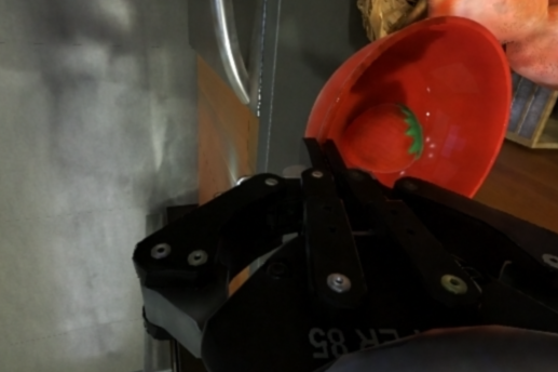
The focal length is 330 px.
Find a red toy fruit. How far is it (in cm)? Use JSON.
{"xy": [391, 129], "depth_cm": 18.7}
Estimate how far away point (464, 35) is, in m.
0.182
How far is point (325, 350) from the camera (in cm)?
6.5
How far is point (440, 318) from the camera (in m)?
0.072
